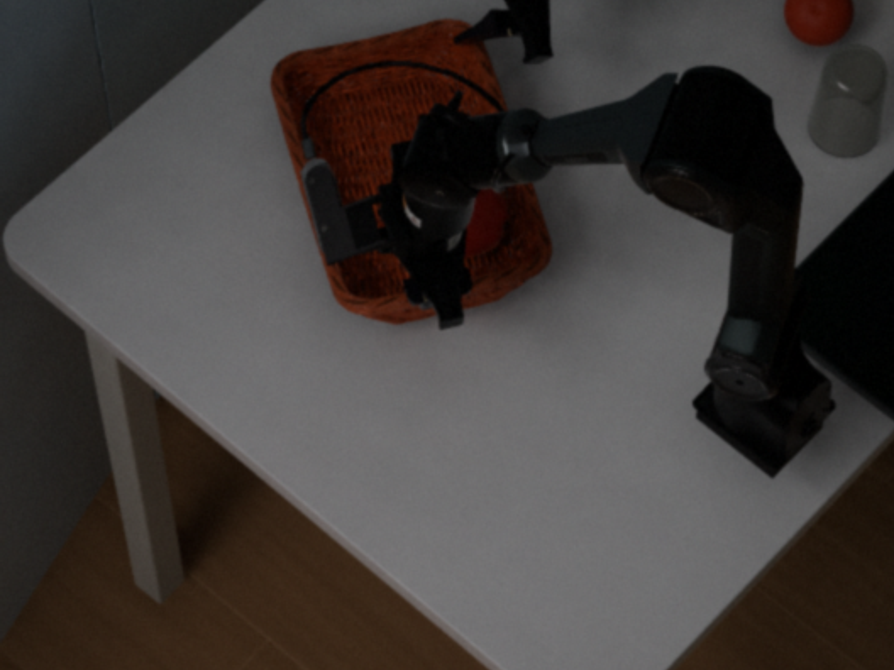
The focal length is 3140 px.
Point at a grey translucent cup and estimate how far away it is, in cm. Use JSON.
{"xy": [857, 102], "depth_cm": 279.4}
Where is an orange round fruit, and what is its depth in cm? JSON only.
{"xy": [822, 2], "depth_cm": 289.0}
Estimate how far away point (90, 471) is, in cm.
345.7
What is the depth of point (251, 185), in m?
2.83
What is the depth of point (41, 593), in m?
3.45
